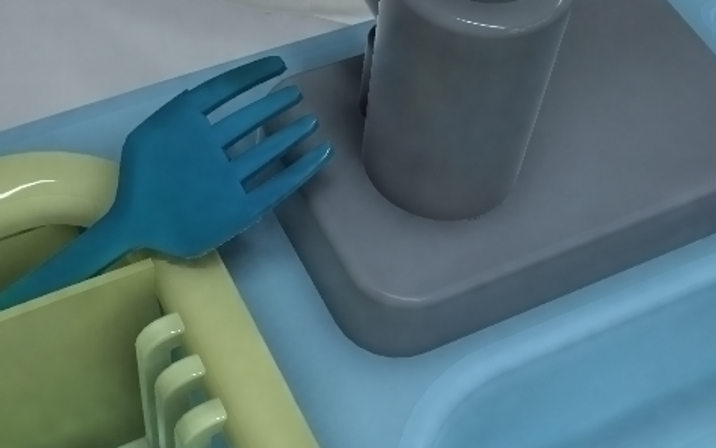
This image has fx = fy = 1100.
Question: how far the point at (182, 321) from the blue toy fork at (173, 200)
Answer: 1.9 centimetres

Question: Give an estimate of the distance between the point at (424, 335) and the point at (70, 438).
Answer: 6.8 centimetres

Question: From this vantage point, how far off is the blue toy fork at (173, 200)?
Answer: 16.9 centimetres

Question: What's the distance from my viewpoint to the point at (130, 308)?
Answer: 17.5 centimetres

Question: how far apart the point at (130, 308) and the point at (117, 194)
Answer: 1.8 centimetres

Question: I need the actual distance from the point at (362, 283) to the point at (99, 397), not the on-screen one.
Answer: 5.5 centimetres

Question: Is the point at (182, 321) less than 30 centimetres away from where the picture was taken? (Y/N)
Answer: Y

